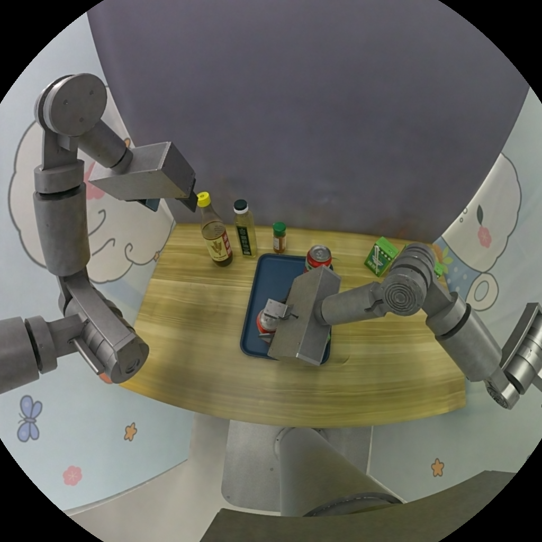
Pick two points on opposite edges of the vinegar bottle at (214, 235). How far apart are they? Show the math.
Real size ≈ 6.0 cm
Edge pixels: (204, 240), (226, 231)
Size in the image = sqrt((226 - 204)^2 + (240 - 231)^2) = 24 px
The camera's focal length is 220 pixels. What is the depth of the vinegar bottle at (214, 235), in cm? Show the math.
Distance = focal length * real size / size in the image = 220 * 6.0 / 24 = 55.0 cm
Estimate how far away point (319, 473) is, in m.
0.220
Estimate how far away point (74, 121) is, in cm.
8.7
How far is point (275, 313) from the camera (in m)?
0.359
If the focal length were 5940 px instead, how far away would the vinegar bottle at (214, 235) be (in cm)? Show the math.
Distance = focal length * real size / size in the image = 5940 * 6.0 / 24 = 1485.0 cm
